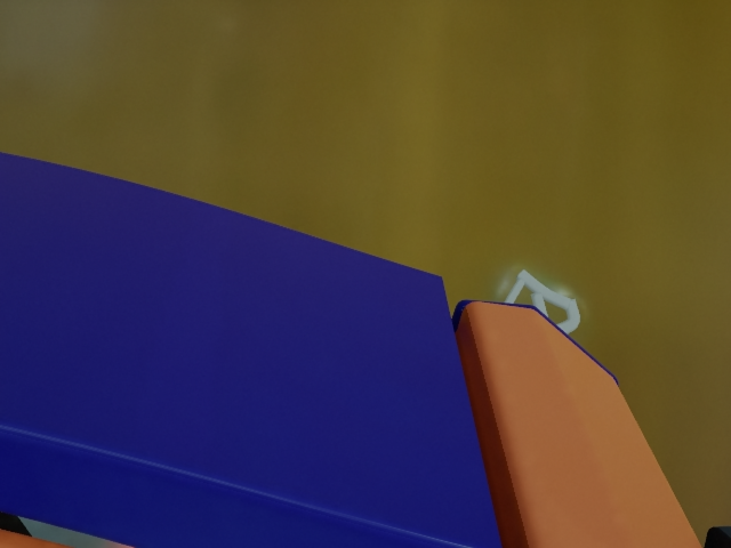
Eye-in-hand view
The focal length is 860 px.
how far apart the point at column 50, row 121 and the point at column 418, row 361
In inches, please.
8.7 in.

How far would I have to move to get from the point at column 617, row 169 to the point at column 624, row 524 in a straight line, in inches?
8.6 in.

Depth of the point at column 551, row 444 from the viewer, in inches?
3.7 in.

Estimate the camera's range to the point at column 50, row 121. In inches, please.
11.1 in.

Is the point at column 418, row 361 more than 2 in from where the picture was taken?
Yes.

How far away does the point at column 617, row 169 sit from the point where this was shot, in inches?
11.2 in.

Which is farther away in this picture, the point at column 624, row 524 or the point at column 665, row 148?
The point at column 665, row 148.

The point at column 553, row 103 and the point at column 665, row 148: distance, in inches?
1.6 in.

